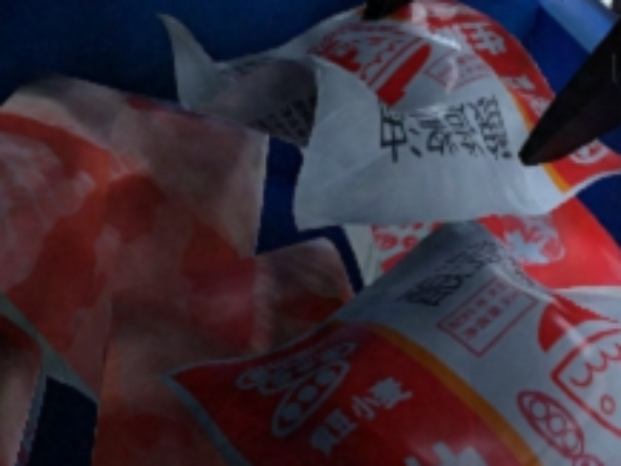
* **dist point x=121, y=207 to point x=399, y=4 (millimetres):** 116
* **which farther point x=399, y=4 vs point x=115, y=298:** point x=399, y=4
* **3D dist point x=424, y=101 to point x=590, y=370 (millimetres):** 93
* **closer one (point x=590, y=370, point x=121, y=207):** point x=590, y=370
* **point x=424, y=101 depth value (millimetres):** 232
